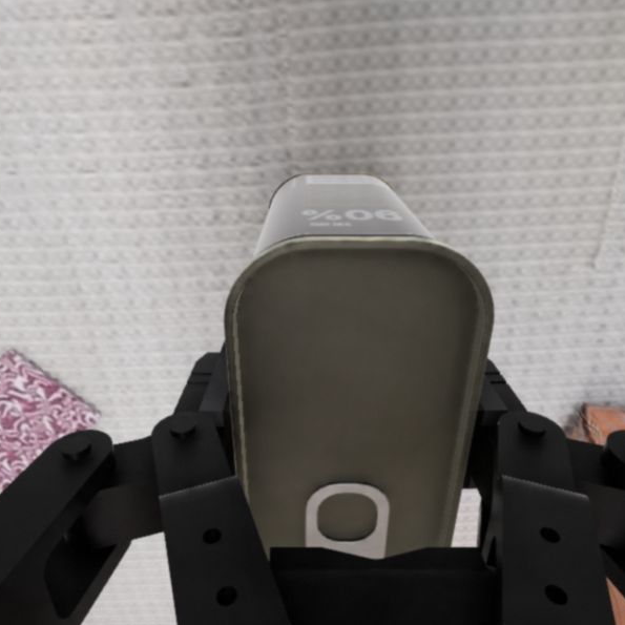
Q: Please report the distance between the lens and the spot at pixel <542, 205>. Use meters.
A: 0.214m
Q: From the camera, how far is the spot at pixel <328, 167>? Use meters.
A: 0.205m
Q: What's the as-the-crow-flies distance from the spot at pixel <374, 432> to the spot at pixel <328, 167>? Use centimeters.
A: 13.4cm
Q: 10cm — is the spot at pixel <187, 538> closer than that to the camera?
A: yes
